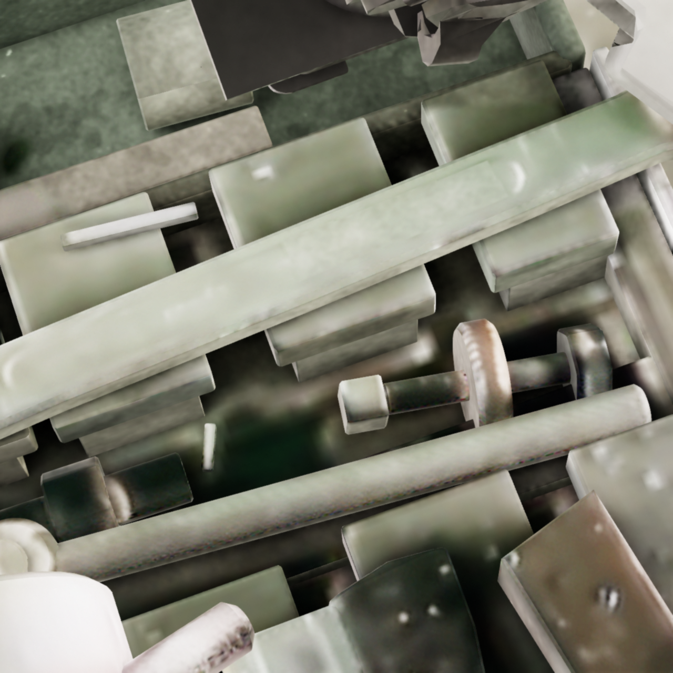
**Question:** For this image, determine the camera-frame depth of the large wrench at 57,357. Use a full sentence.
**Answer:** From the lens, the large wrench at 57,357 is about 21.4 inches away.

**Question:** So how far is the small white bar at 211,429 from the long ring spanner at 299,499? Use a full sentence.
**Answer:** Measured in 3D, the distance from the small white bar at 211,429 to the long ring spanner at 299,499 is 2.0 inches.

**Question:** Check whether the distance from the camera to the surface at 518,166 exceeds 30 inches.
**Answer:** no

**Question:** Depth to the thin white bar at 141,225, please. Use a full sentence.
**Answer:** The thin white bar at 141,225 appears at a camera distance of 22.2 inches.

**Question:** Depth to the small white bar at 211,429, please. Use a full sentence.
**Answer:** From the viewpoint of this photo, the small white bar at 211,429 is 22.7 inches away.

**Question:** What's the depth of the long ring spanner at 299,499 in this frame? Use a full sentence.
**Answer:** The camera's distance to the long ring spanner at 299,499 comes out to 21.1 inches.

